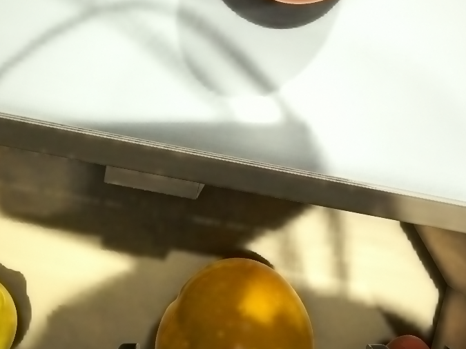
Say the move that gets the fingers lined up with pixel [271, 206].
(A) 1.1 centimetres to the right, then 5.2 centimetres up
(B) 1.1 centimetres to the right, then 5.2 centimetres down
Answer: (A) 1.1 centimetres to the right, then 5.2 centimetres up
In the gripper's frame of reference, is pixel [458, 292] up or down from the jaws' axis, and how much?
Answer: 1.3 centimetres up
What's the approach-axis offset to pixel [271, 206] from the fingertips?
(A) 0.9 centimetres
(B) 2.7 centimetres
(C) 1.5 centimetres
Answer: (B) 2.7 centimetres
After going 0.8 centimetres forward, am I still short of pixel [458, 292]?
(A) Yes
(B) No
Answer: (A) Yes
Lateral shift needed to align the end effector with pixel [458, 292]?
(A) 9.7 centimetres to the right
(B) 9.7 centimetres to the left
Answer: (A) 9.7 centimetres to the right
